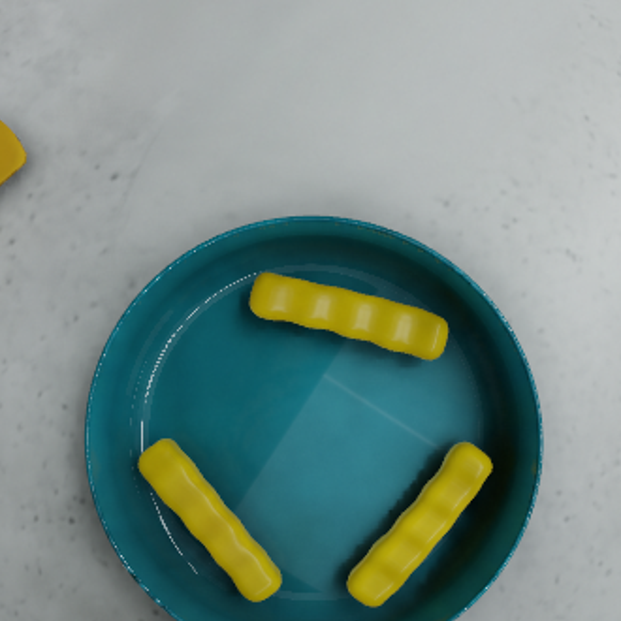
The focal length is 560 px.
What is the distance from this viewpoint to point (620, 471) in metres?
0.148

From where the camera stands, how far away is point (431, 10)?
163 millimetres

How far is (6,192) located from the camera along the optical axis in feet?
0.538

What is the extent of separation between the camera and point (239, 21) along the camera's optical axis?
0.541ft

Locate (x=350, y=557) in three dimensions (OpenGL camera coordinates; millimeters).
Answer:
(11, -70, -147)

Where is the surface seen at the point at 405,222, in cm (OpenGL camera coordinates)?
(2.7, 2.5, -15.7)

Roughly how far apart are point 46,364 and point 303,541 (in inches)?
3.69

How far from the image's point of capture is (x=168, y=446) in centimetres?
14.2

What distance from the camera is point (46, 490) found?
0.510 feet

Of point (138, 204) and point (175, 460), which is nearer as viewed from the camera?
point (175, 460)

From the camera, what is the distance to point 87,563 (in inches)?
6.02

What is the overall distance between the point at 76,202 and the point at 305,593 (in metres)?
0.137

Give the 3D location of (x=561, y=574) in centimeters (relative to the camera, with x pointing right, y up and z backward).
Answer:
(7.6, -8.1, -14.6)

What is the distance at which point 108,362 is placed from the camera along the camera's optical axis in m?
0.135

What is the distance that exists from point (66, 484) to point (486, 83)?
0.180 metres

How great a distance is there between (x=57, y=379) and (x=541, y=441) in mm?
138

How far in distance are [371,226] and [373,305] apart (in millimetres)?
22

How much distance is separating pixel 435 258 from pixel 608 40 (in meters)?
0.114

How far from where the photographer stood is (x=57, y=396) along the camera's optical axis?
158mm
